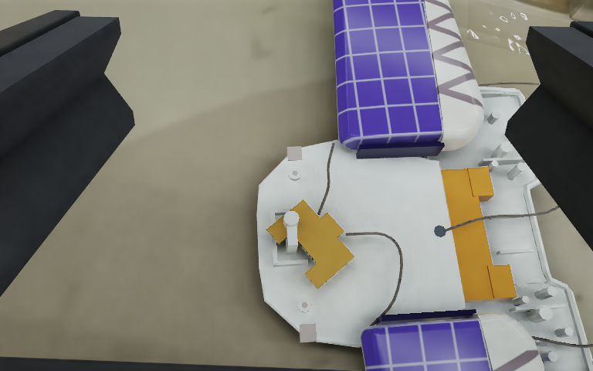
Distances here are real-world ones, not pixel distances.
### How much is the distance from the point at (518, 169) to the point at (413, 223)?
distance from the point at (518, 169) to the point at (413, 223) is roughly 45 mm

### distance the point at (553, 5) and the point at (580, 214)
The vector from the point at (553, 5) to the point at (580, 214) has a length of 211 mm.

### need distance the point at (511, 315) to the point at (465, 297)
The vector from the point at (511, 315) to the point at (465, 297) has a length of 18 mm.

